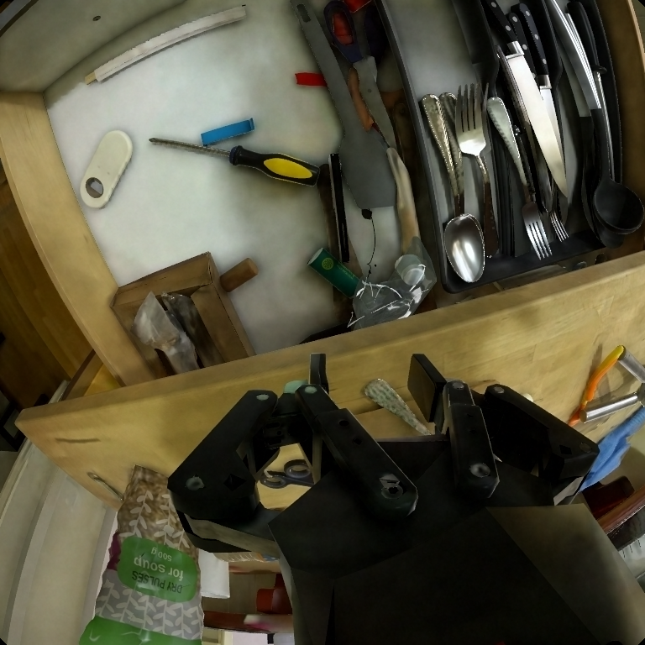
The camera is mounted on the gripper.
distance from camera to the grey spatula @ column 358, row 152 (centimetres) = 30
sensor-to-fork @ column 468, row 142 distance (centimetres) = 28
depth to the metal utensil @ column 380, row 394 (centimetres) = 23
depth reading for the small translucent bag @ column 170, row 341 (centimetres) = 36
the surface at column 244, row 534-to-black ladle @ column 619, row 201 depth gap (centimetres) = 21
estimated depth of the surface at column 406, row 433 (centimetres) = 26
more distant of the surface at column 60, row 486 / the surface at column 123, row 222 = surface at column 60, row 486
